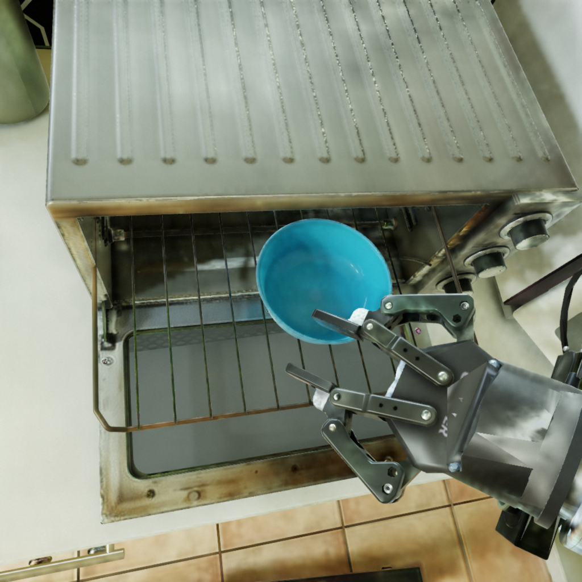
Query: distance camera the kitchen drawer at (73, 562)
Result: About 0.544m.
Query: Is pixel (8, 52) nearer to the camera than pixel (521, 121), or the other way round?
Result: Pixel (521, 121).
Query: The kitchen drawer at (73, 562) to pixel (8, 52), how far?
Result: About 0.590m.
